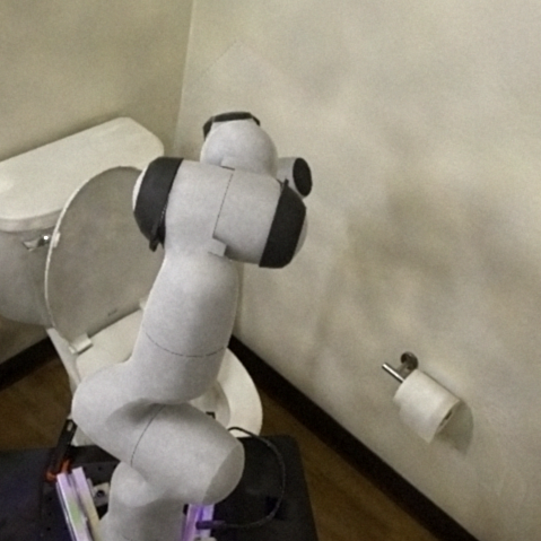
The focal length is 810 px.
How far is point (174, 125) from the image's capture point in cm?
225.7

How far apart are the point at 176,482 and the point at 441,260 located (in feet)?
3.161

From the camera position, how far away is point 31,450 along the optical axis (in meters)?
1.423

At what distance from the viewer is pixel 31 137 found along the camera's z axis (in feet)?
6.160

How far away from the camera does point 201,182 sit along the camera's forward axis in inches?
38.27

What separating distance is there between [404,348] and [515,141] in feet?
2.206

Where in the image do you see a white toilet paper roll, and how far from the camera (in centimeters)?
(416, 407), 193.2 centimeters

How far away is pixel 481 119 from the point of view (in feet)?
5.231

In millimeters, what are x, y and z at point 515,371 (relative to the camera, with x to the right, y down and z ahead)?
(560, 228, 1828)

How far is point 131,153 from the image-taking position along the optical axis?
1927 mm

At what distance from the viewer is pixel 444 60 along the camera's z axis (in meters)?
1.592

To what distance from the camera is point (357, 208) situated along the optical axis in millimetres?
1938

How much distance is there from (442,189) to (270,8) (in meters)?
0.582

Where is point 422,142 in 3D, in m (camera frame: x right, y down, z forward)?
(0.332, -0.278, 1.720)

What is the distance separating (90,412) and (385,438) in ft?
4.280

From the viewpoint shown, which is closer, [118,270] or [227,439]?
[227,439]
